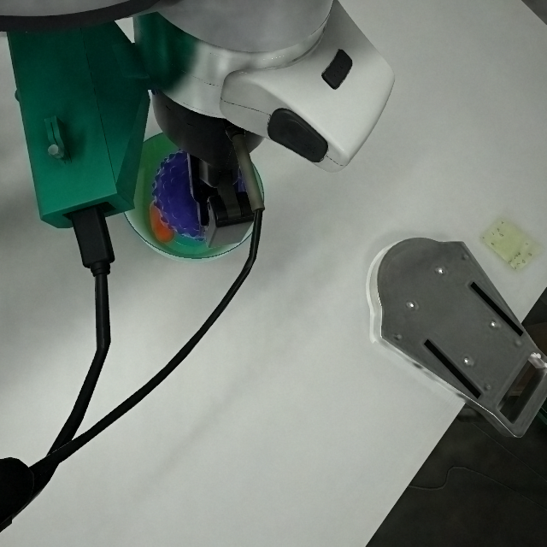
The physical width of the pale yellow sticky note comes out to three inches.
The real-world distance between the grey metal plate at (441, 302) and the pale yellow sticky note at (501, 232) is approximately seven inches.
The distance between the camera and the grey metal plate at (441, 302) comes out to twenty-two inches.
